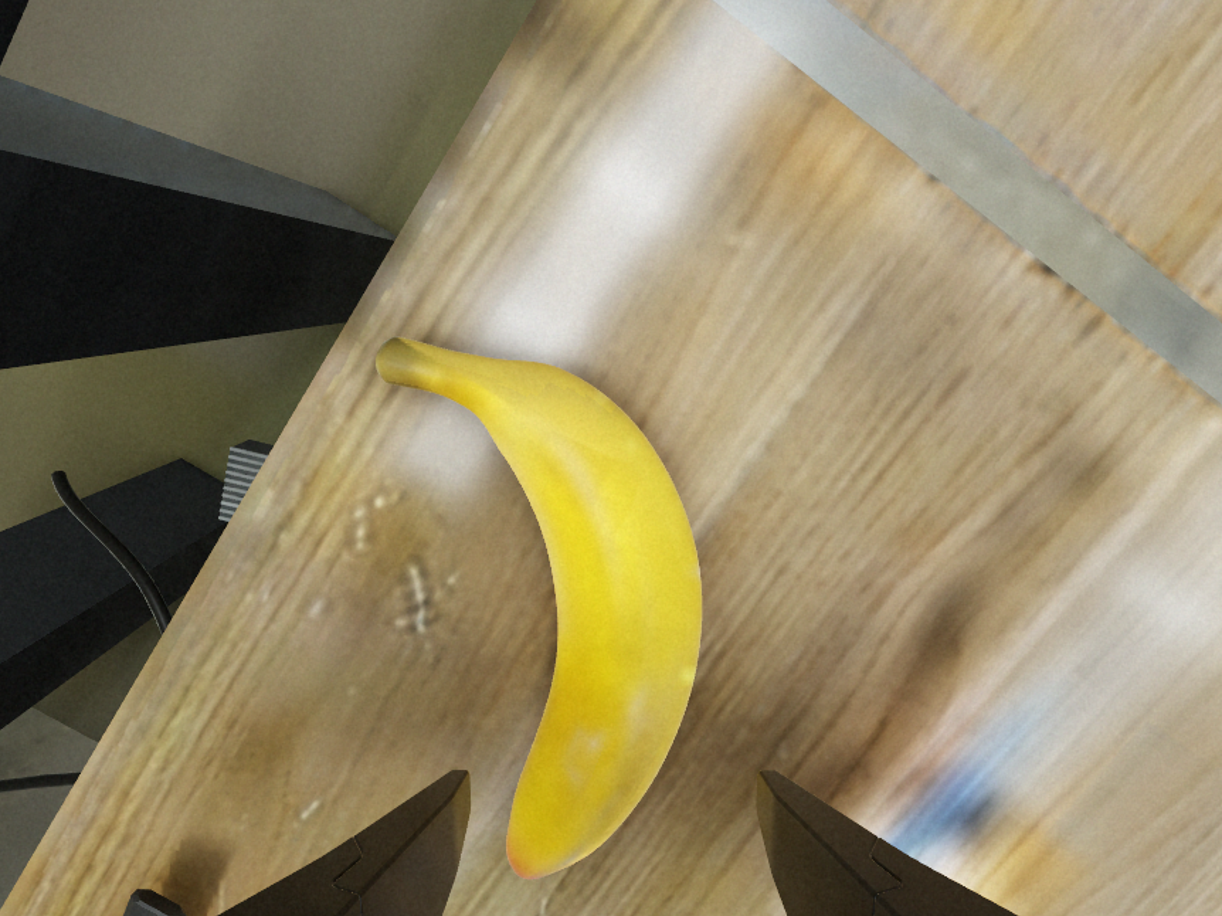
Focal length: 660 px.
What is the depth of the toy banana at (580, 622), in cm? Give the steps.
Real span ≈ 12.3 cm
Edges: (510, 360), (631, 811)
Span in pixels = √((631 - 510)² + (811 - 360)²) = 467 px
Distance = focal length · real span / span in pixels = 660 · 12.3 / 467 = 17.4 cm
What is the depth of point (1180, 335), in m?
0.185
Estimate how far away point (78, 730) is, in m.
1.181
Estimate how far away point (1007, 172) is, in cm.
17.5
